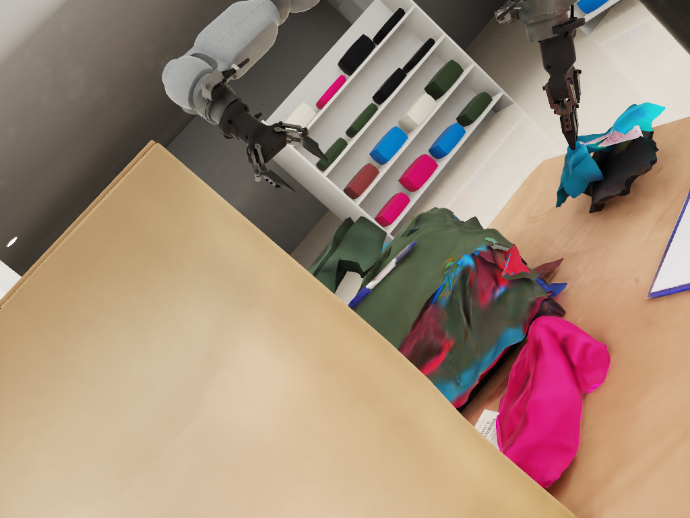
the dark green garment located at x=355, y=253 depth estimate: 107.3 centimeters
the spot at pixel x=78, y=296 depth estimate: 48.1 centimeters
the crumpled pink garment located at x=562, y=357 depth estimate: 77.8 centimeters
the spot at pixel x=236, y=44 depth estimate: 120.3 centimeters
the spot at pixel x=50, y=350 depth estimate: 47.3 centimeters
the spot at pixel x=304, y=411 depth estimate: 52.1 centimeters
